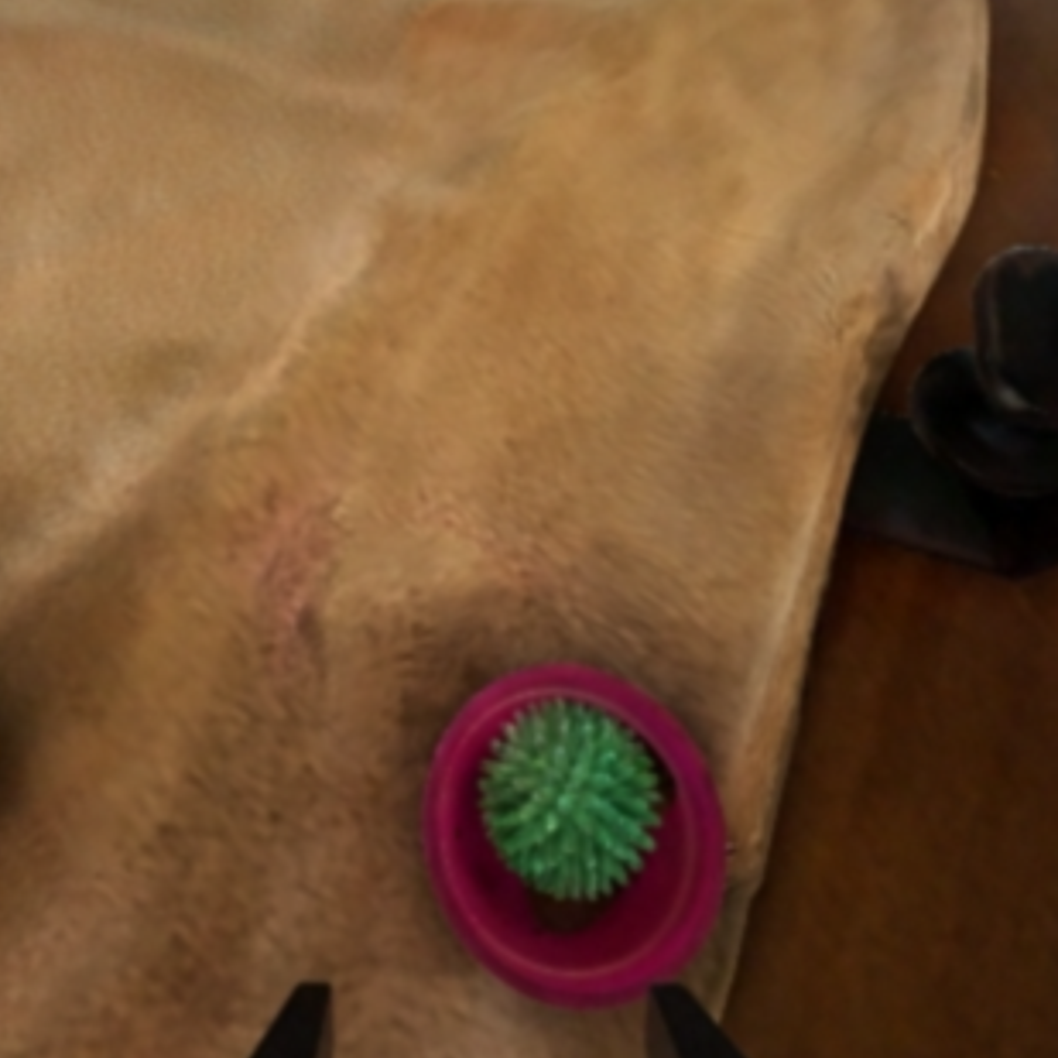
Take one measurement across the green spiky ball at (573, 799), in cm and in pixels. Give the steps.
True size ≈ 3.7 cm
Endpoints: (479, 799), (660, 799)
Apparent size = 660 - 479 = 181 px
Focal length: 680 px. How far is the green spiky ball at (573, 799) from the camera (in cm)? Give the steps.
Depth = focal length × true size / apparent size = 680 × 3.7 / 181 = 13.9 cm
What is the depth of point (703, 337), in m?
0.207
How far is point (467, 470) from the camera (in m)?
0.205
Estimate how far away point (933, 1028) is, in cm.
14.9
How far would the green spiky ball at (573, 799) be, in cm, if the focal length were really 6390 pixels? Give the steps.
Depth = focal length × true size / apparent size = 6390 × 3.7 / 181 = 130.6 cm
